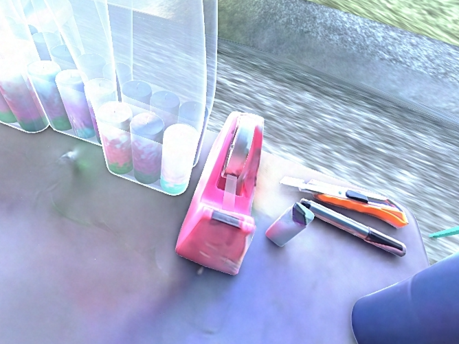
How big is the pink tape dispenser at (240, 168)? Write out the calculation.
Real size ~ 18.4 cm
Opposite edges: (204, 266), (261, 116)
Size in the image = sqrt((261 - 204)**2 + (266 - 116)**2) = 160 px
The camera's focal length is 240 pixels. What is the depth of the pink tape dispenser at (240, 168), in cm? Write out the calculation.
Depth = focal length * real size / size in the image = 240 * 18.4 / 160 = 27.6 cm
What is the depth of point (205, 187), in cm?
26.6
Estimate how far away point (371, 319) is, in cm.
23.7
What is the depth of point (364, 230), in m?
0.322
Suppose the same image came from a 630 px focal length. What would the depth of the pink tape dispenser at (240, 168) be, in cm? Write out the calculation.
Depth = focal length * real size / size in the image = 630 * 18.4 / 160 = 72.5 cm
